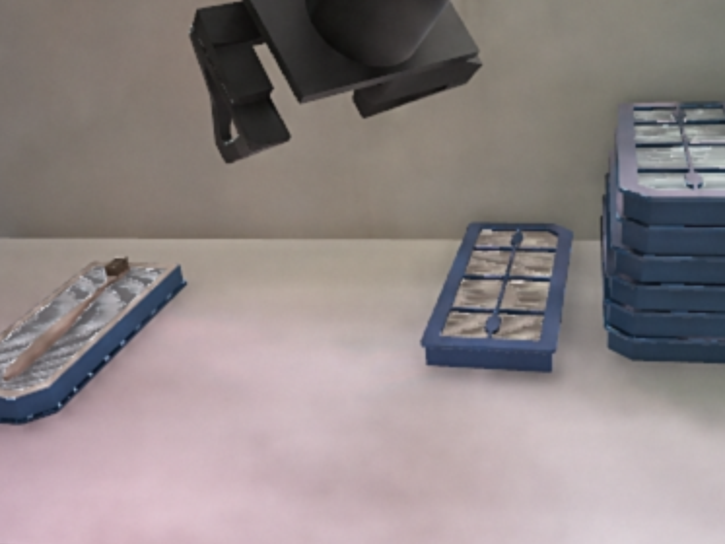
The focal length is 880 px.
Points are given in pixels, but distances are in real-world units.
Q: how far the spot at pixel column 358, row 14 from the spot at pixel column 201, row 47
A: about 77mm
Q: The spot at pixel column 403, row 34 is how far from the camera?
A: about 377mm
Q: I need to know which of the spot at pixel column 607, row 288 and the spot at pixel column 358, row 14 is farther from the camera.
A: the spot at pixel column 607, row 288
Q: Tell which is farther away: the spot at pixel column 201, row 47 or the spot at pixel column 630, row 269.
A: the spot at pixel column 630, row 269
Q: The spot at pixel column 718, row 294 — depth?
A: about 521mm
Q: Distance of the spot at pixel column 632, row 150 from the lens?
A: about 580mm
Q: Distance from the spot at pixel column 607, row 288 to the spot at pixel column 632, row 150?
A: about 94mm
